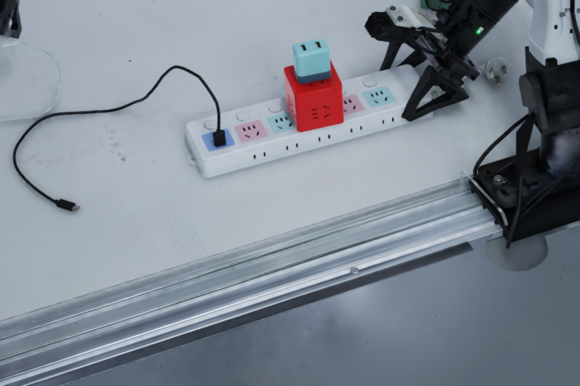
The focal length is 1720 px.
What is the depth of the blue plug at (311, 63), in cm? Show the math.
Real size ≈ 5.0 cm
Endpoints: (307, 41), (316, 81)
Size in pixels = √((316 - 307)² + (81 - 41)²) = 41 px
Distance = focal length × real size / size in pixels = 1720 × 5.0 / 41 = 209.8 cm
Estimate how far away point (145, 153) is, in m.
2.14
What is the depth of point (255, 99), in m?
2.20
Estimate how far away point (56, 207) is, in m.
2.08
